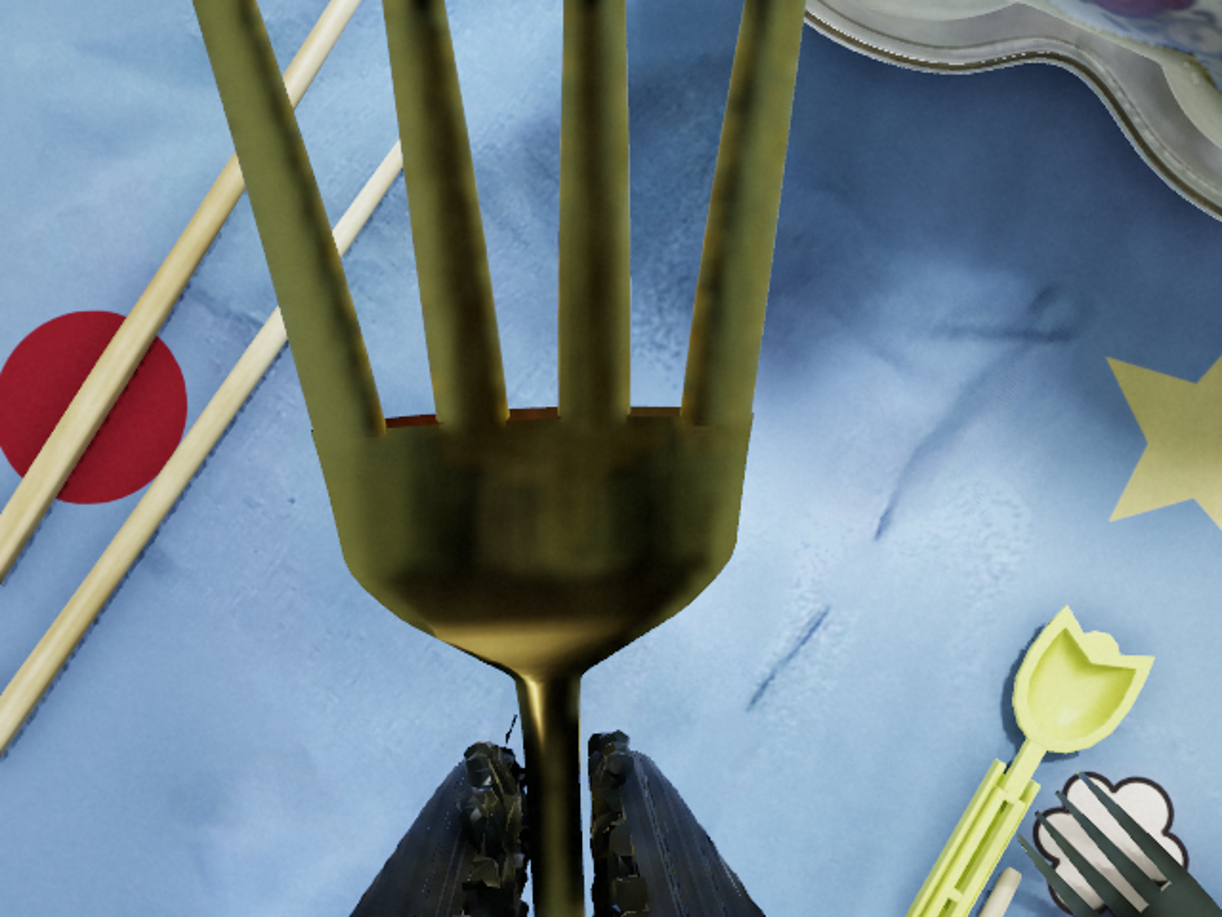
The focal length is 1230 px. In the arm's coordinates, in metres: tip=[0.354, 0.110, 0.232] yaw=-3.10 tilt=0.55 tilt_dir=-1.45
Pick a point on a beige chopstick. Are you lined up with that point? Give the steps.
Beige chopstick: at (155, 300)
Spot straight below the gripper: (594, 634)
Offset right in the image: about -0.095 m
Offset up in the image: about 0.074 m
Image right, in the arm's axes = (cos(yaw), sin(yaw)) = (cos(-3.10), sin(-3.10)) = (-0.999, -0.042)
Image up, in the arm's axes = (-sin(yaw), cos(yaw)) = (0.042, -0.999)
Move = offset right * image right + offset up * image up = -0.095 * (-0.999, -0.042) + 0.074 * (0.042, -0.999) = (0.098, -0.070) m
Goal = tip + move = (0.354, 0.110) + (0.098, -0.070) = (0.452, 0.040) m
Distance to move = sqrt(0.098^2 + (-0.070)^2) = 0.120 m
Lined up (within 0.02 m)? 0.120 >= 0.02, so no
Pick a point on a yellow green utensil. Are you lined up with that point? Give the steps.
Yellow green utensil: at (1062, 682)
Spot straight below the gripper: (594, 634)
Offset right in the image: about 0.102 m
Offset up in the image: about -0.011 m
Image right, in the arm's axes = (cos(yaw), sin(yaw)) = (cos(-3.10), sin(-3.10)) = (-0.999, -0.042)
Image up, in the arm's axes = (-sin(yaw), cos(yaw)) = (0.042, -0.999)
Move = offset right * image right + offset up * image up = 0.102 * (-0.999, -0.042) + (-0.011) * (0.042, -0.999) = (-0.102, 0.007) m
Goal = tip + move = (0.354, 0.110) + (-0.102, 0.007) = (0.252, 0.117) m
Distance to move = sqrt((-0.102)^2 + 0.007^2) = 0.102 m
Lined up (within 0.02 m)? 0.102 >= 0.02, so no
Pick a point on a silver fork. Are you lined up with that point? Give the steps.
Silver fork: at (1161, 904)
Spot straight below the gripper: (594, 634)
Offset right in the image: about 0.121 m
Offset up in the image: about -0.058 m
Image right, in the arm's axes = (cos(yaw), sin(yaw)) = (cos(-3.10), sin(-3.10)) = (-0.999, -0.042)
Image up, in the arm's axes = (-sin(yaw), cos(yaw)) = (0.042, -0.999)
Move = offset right * image right + offset up * image up = 0.121 * (-0.999, -0.042) + (-0.058) * (0.042, -0.999) = (-0.123, 0.053) m
Goal = tip + move = (0.354, 0.110) + (-0.123, 0.053) = (0.231, 0.163) m
Distance to move = sqrt((-0.123)^2 + 0.053^2) = 0.134 m
Lined up (within 0.02 m)? 0.134 >= 0.02, so no
